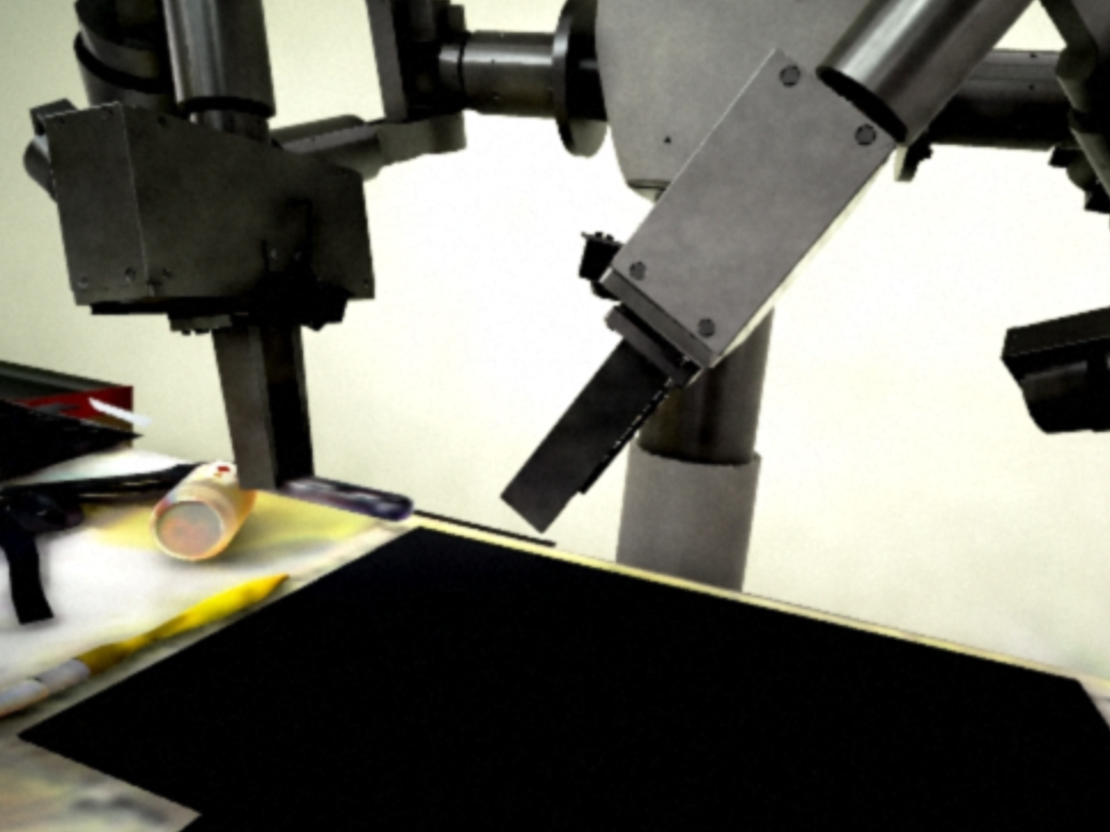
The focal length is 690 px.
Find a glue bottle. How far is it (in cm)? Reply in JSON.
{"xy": [205, 513], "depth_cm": 56.9}
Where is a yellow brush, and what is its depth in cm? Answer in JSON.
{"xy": [65, 679], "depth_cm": 39.9}
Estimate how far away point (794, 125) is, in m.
0.193
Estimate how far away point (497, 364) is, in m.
2.041
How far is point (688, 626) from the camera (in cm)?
56.2
